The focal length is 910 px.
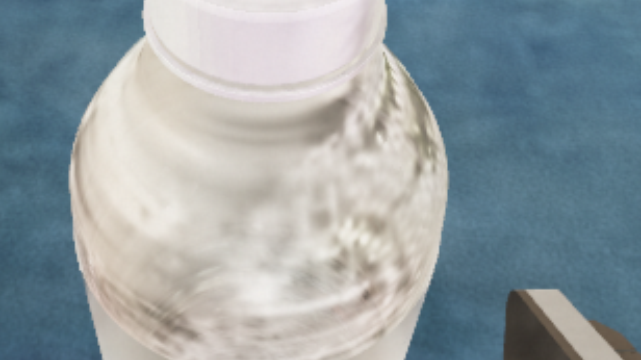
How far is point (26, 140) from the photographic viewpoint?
35.7 cm

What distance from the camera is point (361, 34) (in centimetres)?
10.8

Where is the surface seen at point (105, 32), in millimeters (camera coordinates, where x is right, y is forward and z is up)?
(-95, 396, 65)

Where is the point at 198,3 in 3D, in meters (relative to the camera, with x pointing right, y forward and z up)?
(-0.014, 0.099, 0.020)

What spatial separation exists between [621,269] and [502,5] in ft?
0.467

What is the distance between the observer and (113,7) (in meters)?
0.406

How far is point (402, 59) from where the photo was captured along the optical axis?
0.398 metres

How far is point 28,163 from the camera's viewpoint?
1.149 ft

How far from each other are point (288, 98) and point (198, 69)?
0.011 meters

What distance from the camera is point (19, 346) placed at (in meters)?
0.304

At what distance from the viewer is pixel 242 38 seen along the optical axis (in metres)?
0.101

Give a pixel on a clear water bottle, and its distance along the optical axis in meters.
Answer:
(277, 254), 0.119 meters

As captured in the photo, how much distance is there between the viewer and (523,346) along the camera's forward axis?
0.139 m
